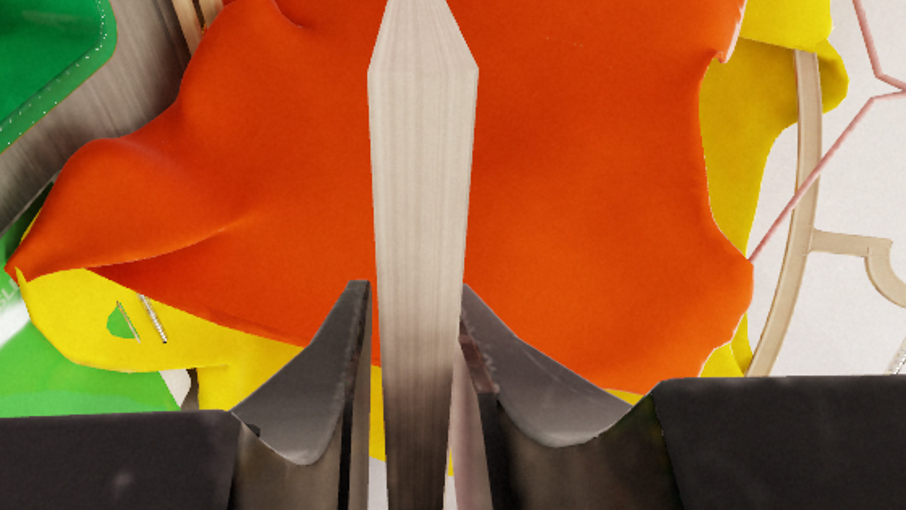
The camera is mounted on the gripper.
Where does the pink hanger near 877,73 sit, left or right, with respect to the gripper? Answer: Right
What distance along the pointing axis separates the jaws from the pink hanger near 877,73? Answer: 25.6 centimetres
